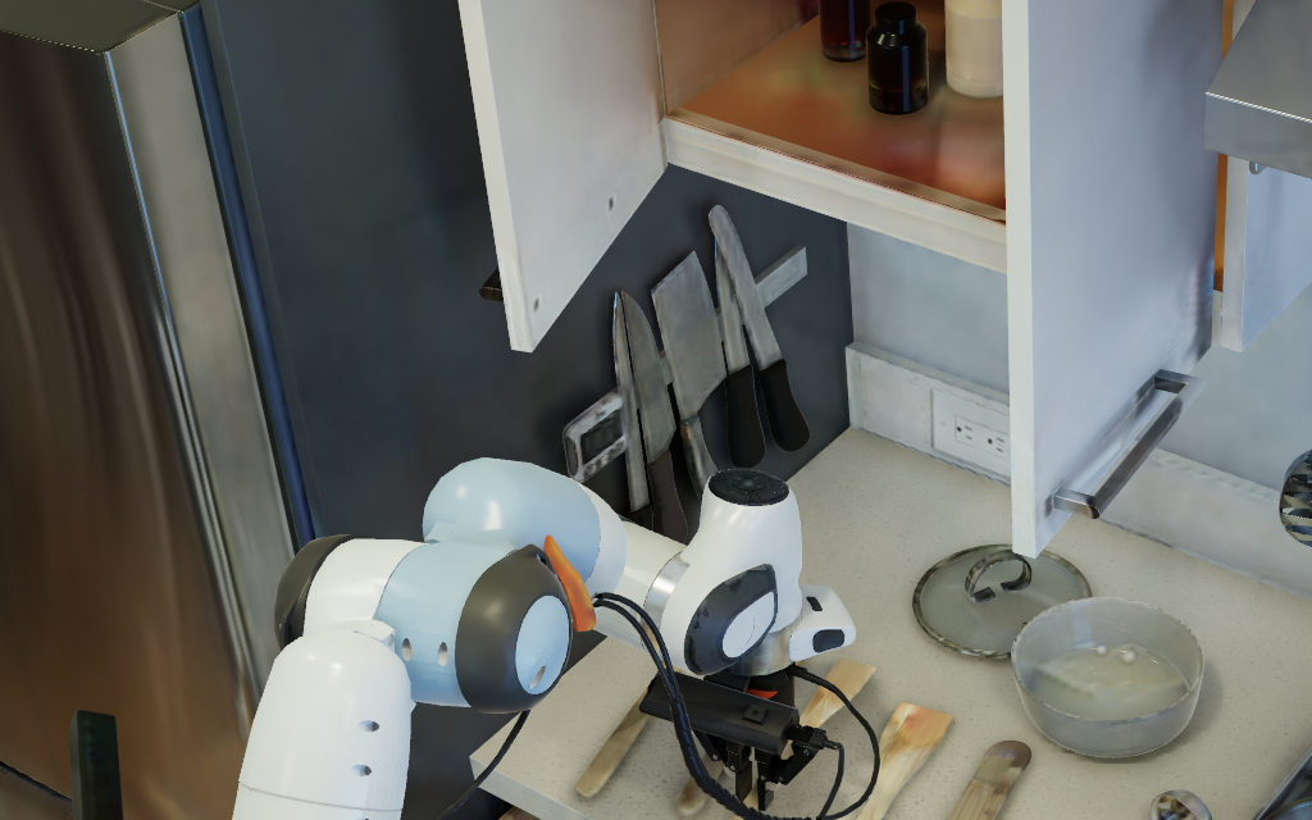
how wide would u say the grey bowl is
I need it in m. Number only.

0.18

